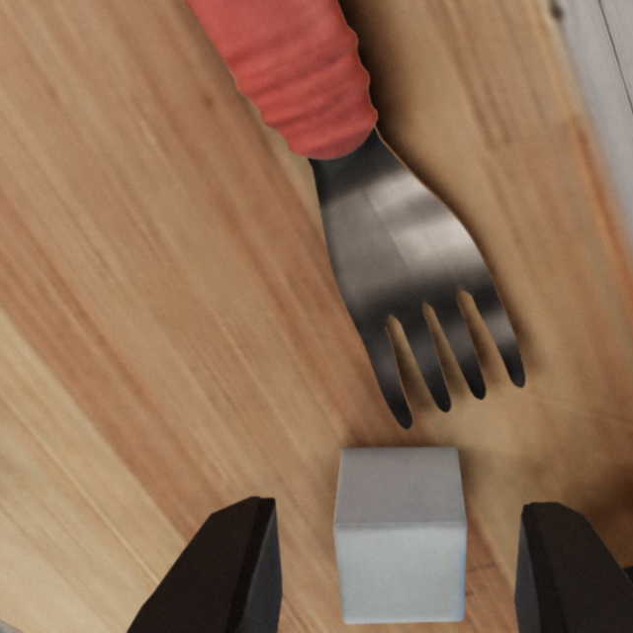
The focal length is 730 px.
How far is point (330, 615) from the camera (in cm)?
17.0
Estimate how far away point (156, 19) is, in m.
0.112
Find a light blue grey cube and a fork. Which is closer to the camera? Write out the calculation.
Light blue grey cube: pixel (388, 578), depth ≈ 13.2 cm
Fork: pixel (268, 51), depth ≈ 10.0 cm
Compare the depths: 10.0 < 13.2
Closer: fork
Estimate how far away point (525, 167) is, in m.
0.123
